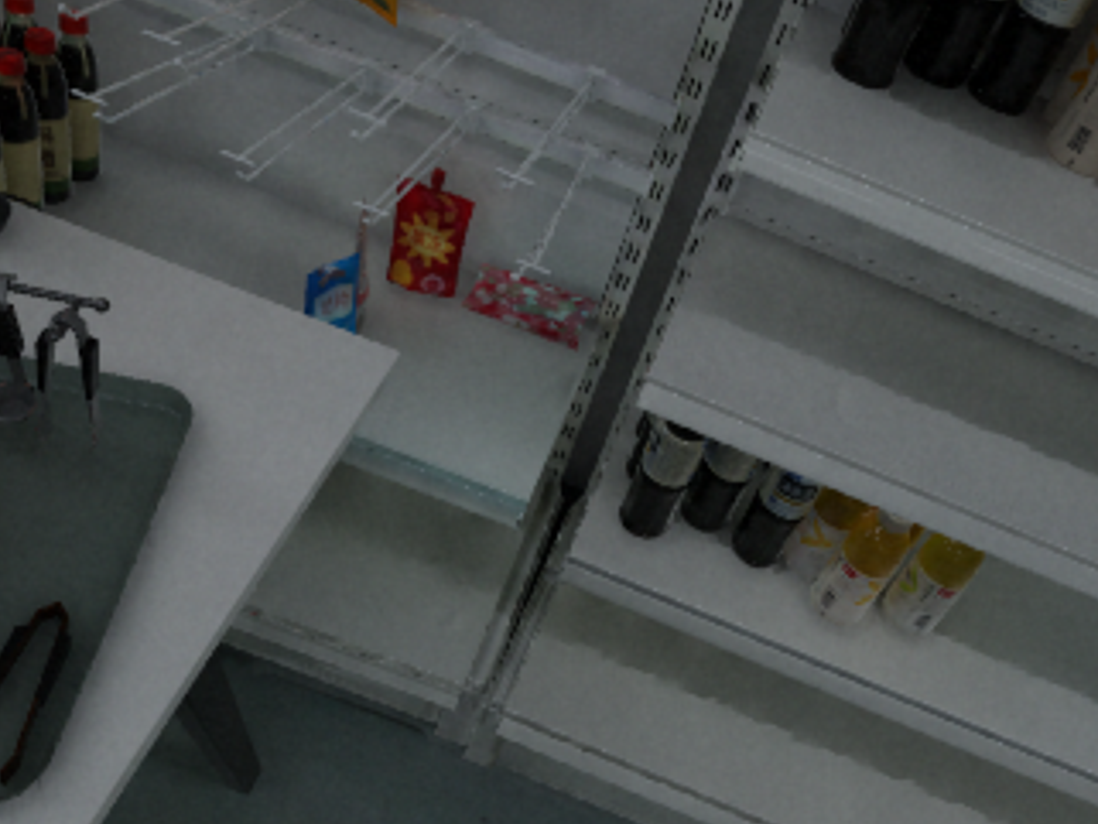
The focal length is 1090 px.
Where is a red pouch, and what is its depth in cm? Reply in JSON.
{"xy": [439, 247], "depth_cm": 143.7}
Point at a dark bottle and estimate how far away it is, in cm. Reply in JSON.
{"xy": [655, 511], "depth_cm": 130.6}
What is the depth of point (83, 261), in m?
0.976
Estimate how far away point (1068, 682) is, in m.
1.374
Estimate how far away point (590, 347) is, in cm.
149.1
